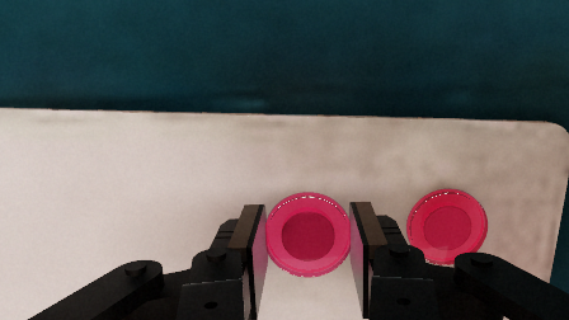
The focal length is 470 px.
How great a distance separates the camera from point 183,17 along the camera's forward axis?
0.167 meters

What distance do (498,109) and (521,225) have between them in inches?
1.82

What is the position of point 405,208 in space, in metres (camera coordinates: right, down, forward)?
(0.046, 0.019, 0.179)

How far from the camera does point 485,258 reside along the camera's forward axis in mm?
106

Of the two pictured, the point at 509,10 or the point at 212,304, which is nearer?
the point at 212,304

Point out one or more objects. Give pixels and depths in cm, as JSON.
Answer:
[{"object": "pink disc", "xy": [320, 225], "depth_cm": 15.4}]

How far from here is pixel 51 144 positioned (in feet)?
0.577

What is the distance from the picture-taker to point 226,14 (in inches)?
6.53

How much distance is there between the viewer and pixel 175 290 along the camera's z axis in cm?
11.2

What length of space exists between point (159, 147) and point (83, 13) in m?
0.053

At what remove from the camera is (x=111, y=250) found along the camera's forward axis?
0.186 meters

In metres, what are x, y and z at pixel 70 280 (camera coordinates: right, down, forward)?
(-0.086, 0.048, 0.190)

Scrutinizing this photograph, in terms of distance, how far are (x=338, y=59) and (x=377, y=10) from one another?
0.069ft

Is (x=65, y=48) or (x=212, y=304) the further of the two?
(x=65, y=48)

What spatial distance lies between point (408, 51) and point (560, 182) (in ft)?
0.251

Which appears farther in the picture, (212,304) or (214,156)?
(214,156)

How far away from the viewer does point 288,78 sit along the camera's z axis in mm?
171

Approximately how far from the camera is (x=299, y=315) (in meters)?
0.192
